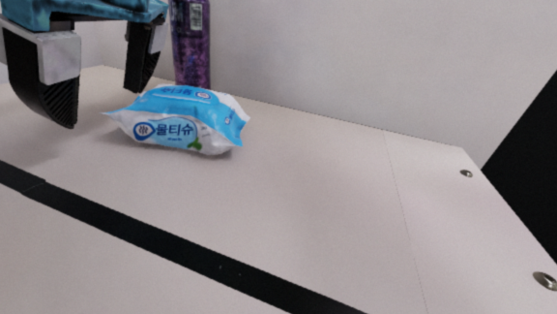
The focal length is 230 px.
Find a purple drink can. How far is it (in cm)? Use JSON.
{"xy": [190, 35], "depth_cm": 31.3}
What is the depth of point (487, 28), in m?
0.277
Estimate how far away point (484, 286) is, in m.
0.159
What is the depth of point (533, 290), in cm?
16.1
